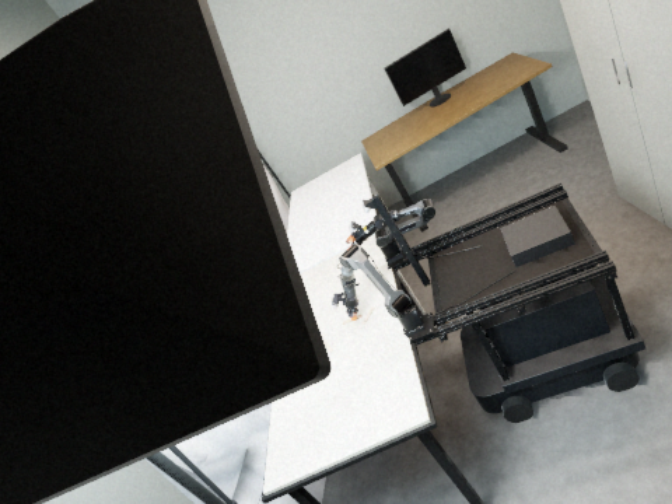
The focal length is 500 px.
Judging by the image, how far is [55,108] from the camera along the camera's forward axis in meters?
0.860

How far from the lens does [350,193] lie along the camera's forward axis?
11.822ft

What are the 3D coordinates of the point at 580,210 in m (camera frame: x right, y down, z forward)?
(1.667, -0.281, 3.291)

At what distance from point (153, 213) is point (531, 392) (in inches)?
81.45

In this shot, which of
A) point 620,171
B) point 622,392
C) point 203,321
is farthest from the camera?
point 620,171

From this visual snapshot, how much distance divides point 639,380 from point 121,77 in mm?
2311

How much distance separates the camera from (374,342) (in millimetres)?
2209

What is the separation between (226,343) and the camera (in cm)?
75.2

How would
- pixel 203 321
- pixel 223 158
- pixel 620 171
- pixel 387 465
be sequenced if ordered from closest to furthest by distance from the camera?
1. pixel 203 321
2. pixel 223 158
3. pixel 387 465
4. pixel 620 171

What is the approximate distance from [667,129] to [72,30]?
2.403 metres

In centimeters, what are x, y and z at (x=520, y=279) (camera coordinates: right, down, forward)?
(77.4, 11.5, 204.3)

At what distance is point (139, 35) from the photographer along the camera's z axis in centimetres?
96.4

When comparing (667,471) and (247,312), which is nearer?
(247,312)

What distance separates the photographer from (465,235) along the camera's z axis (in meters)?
2.453

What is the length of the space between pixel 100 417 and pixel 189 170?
427mm

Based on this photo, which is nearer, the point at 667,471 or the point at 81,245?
the point at 81,245

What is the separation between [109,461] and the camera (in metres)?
0.865

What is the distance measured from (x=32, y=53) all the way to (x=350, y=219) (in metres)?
2.467

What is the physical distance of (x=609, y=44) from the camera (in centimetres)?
230.9

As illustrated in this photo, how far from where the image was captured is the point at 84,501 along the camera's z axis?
1.422 m

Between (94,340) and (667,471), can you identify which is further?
(667,471)

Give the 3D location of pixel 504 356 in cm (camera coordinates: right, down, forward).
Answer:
(79.8, 49.3, 230.4)

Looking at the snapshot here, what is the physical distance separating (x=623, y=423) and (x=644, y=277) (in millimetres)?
896
